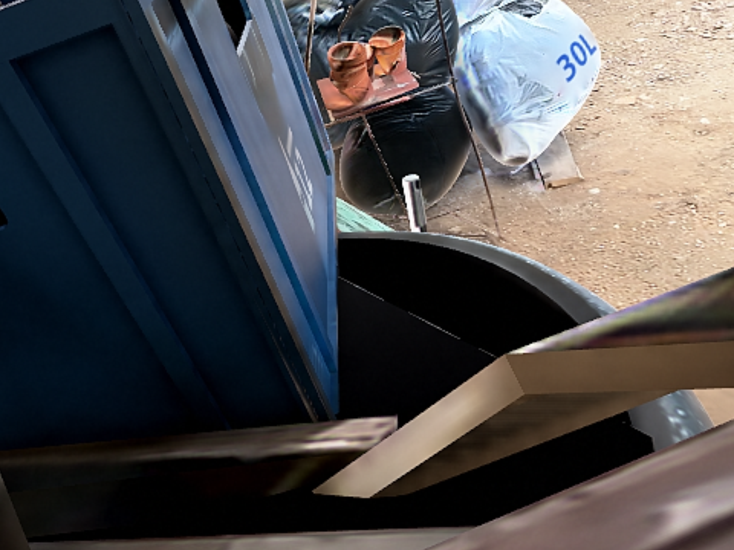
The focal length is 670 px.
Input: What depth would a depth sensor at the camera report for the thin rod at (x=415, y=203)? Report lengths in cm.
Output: Approximately 96.3 centimetres
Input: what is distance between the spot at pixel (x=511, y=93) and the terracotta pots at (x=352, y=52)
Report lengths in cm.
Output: Approximately 64.9 centimetres
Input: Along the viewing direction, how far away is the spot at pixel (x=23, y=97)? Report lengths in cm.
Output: Approximately 24.5 centimetres
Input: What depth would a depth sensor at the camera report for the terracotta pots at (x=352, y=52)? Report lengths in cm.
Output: Approximately 166.6 centimetres
